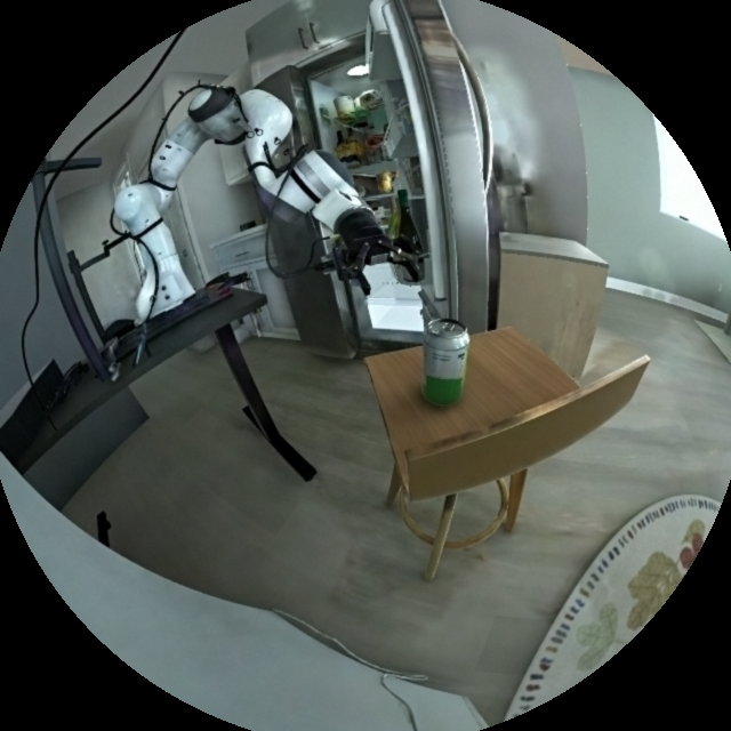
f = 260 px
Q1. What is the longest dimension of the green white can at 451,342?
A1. 128 millimeters

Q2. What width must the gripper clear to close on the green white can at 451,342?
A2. 62 millimeters

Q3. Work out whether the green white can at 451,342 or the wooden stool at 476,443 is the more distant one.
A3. the green white can

